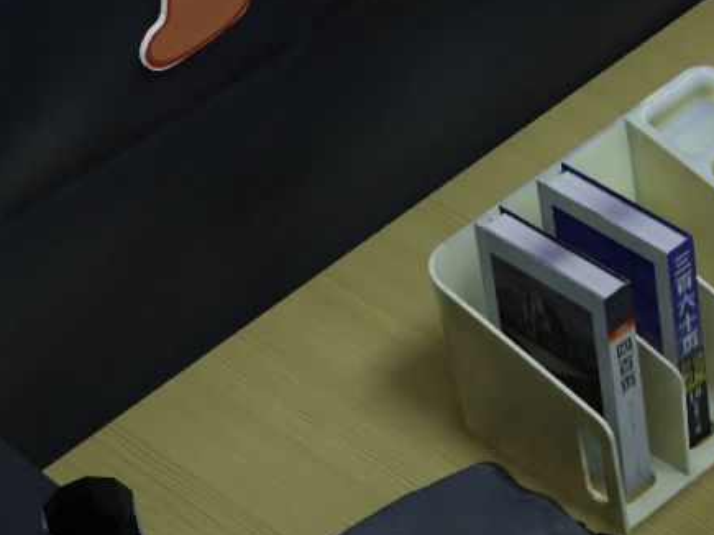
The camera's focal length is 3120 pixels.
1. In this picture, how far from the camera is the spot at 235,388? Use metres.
Approx. 2.95 meters.
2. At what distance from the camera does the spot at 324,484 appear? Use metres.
Approx. 2.83 meters.
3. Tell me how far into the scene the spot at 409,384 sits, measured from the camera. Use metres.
Approx. 2.92 meters.
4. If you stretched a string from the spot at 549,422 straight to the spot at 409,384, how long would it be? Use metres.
Approx. 0.23 meters.
